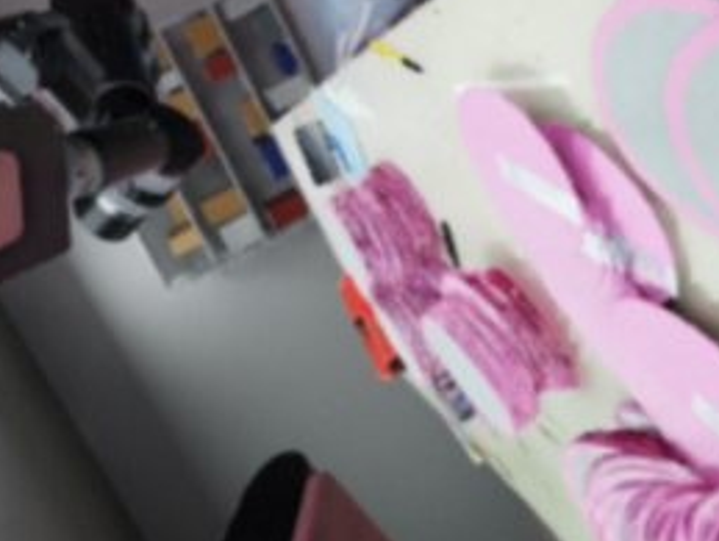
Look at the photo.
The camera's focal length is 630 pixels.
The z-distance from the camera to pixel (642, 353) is 577 mm.
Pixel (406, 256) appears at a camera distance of 1019 mm.
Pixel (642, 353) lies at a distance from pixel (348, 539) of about 514 mm.
